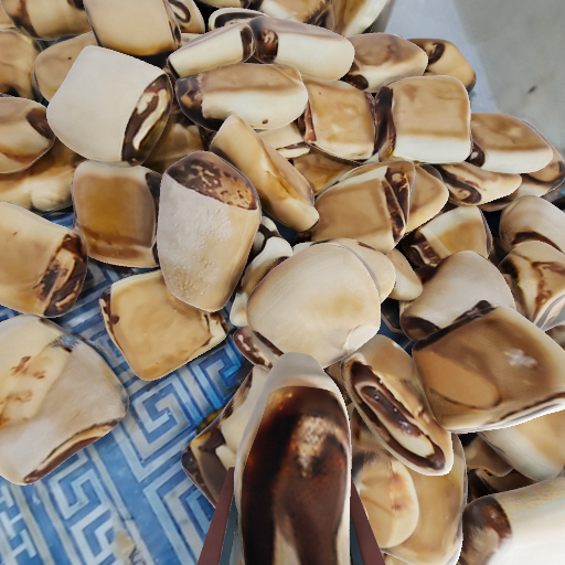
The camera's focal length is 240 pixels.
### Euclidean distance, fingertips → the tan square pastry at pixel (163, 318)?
20 cm.

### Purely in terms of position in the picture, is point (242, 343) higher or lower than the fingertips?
Higher.

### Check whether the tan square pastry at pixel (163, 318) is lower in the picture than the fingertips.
No.

